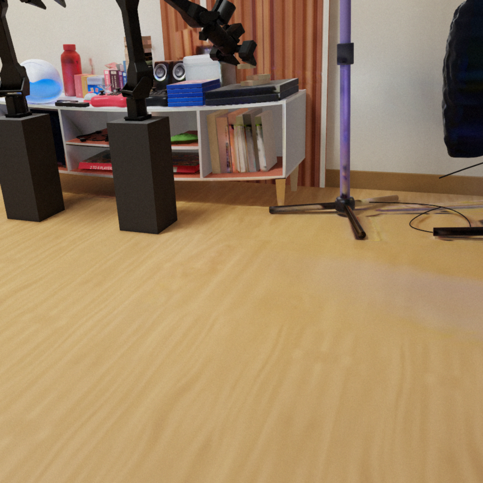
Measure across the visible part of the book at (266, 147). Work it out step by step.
Actual span ≈ 20.2 cm
Opposite edges: (263, 112), (268, 169)
Apparent span = sqrt((268 - 263)^2 + (169 - 112)^2) = 57 px
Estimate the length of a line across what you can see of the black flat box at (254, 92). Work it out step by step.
Actual span ≈ 34.3 cm
Opposite edges: (205, 97), (298, 88)
Apparent span = sqrt((298 - 205)^2 + (97 - 88)^2) = 93 px
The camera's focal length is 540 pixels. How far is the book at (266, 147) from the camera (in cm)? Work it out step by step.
Distance = focal length * actual span / apparent span = 540 * 20.2 / 57 = 191.4 cm
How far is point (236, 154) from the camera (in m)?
1.922
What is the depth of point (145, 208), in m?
1.694
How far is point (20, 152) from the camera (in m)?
1.784
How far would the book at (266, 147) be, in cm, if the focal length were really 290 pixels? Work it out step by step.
Distance = focal length * actual span / apparent span = 290 * 20.2 / 57 = 102.8 cm
